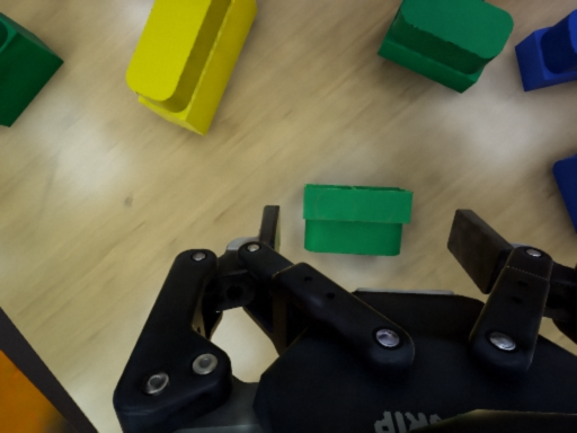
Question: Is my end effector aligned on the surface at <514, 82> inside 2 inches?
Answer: No

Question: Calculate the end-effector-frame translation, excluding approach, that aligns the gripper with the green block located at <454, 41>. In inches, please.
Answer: 2.0 inches to the right; 3.3 inches up

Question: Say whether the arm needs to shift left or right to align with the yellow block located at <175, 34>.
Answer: Left

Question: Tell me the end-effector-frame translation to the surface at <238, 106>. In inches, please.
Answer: 3.0 inches to the left; 1.8 inches up; 3.1 inches forward

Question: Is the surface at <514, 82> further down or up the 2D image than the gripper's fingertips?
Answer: Up

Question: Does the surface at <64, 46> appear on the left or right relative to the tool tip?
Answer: Left

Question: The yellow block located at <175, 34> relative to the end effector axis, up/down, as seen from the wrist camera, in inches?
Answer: 3.4 inches up

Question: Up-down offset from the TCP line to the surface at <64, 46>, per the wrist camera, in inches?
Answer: 3.2 inches up

